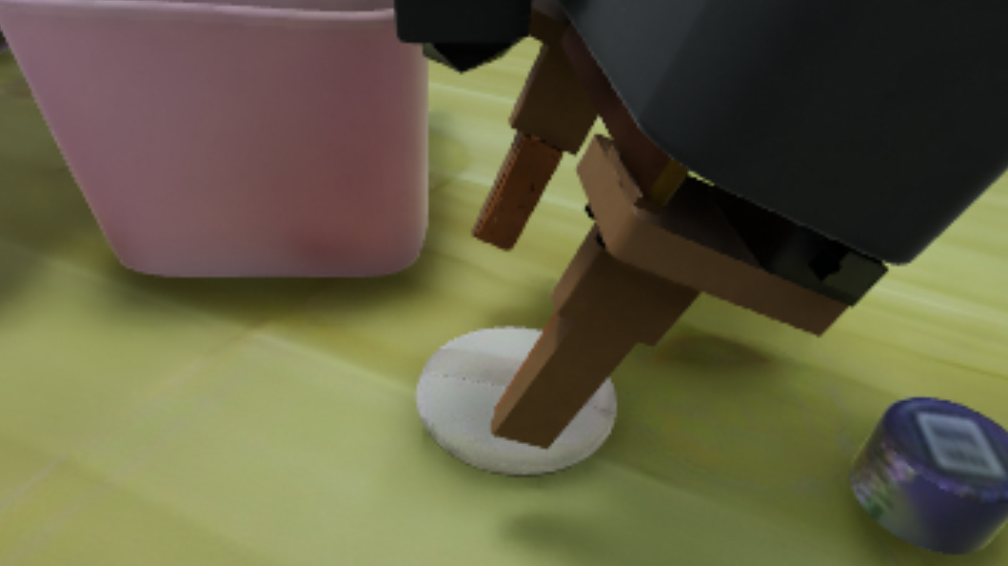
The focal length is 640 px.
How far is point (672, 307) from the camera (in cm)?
11.3
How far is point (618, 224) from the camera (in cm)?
8.2
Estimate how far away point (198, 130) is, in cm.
18.3
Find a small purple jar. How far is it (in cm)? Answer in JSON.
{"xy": [955, 493], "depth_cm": 14.6}
